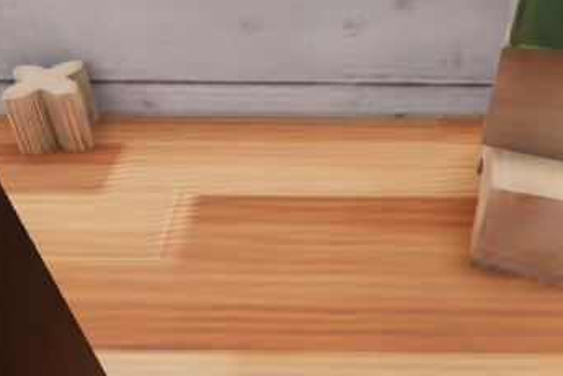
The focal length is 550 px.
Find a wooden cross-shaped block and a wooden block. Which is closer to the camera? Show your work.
Wooden cross-shaped block: at (49, 113), depth ≈ 19.3 cm
Wooden block: at (549, 241), depth ≈ 14.2 cm
Comparison: 14.2 < 19.3
Closer: wooden block
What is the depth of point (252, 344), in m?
0.136
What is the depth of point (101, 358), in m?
0.133
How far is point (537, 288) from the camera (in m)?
0.150
